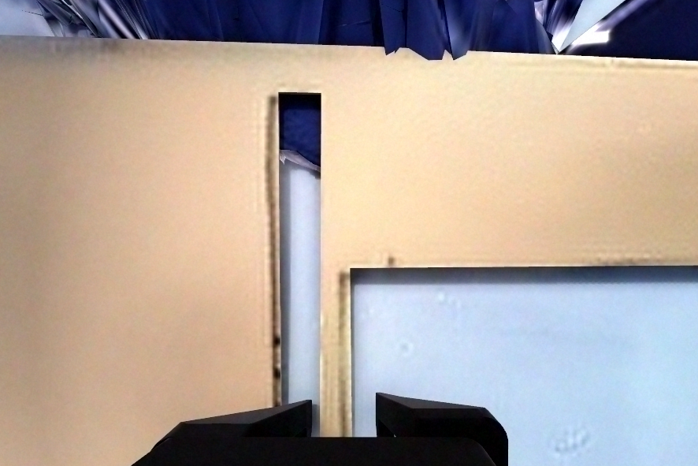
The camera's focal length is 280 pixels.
**How far are you from the spot at (45, 29)? Measure from the fingertips.
(A) 0.113 m (B) 0.054 m (C) 0.236 m (D) 0.494 m**
C

